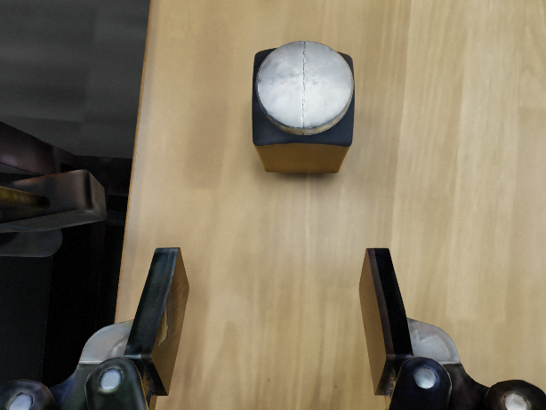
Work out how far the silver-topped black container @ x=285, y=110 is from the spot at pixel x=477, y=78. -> 0.118m.
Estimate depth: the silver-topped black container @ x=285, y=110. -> 0.142m.
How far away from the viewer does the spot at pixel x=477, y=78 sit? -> 0.210m.
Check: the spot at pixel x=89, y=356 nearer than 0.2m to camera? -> Yes.
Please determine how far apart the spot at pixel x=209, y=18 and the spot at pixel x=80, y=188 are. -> 0.100m.
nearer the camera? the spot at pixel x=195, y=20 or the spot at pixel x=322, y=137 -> The spot at pixel x=322, y=137.
